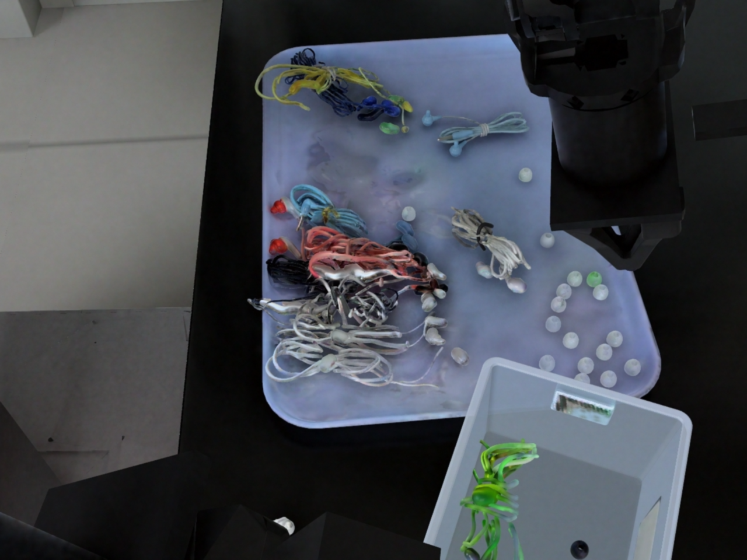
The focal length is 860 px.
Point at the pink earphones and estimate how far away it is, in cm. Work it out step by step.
Position in the image: (387, 263)
Opposite edges: (273, 239), (426, 281)
Apparent size = sqrt((426 - 273)^2 + (281 - 239)^2) = 159 px
True size: about 11.8 cm
Depth = focal length * true size / apparent size = 860 * 11.8 / 159 = 63.8 cm
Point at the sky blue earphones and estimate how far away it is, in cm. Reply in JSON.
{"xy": [328, 217], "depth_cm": 63.5}
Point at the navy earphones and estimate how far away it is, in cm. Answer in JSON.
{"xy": [365, 102], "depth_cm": 71.6}
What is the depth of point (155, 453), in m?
0.77
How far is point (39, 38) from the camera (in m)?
1.51
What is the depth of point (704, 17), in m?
0.81
